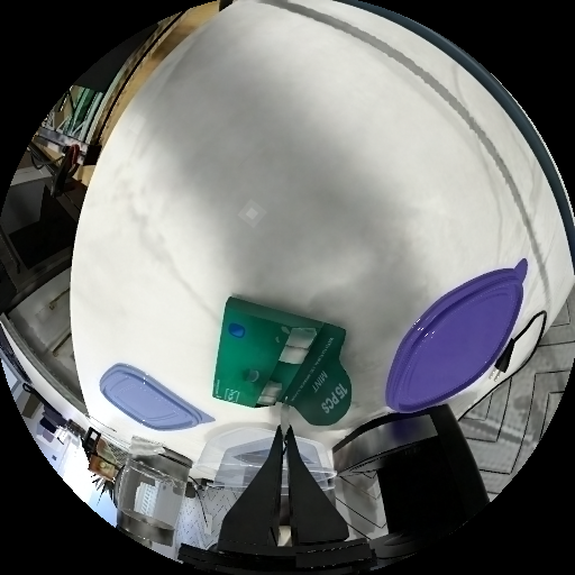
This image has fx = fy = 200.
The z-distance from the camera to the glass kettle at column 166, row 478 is 22.6 centimeters.
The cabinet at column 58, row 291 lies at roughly 44.4 centimeters from the camera.
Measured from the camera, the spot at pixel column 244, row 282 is 10.3 centimeters away.
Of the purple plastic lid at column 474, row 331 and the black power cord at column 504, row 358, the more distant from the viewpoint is the black power cord.
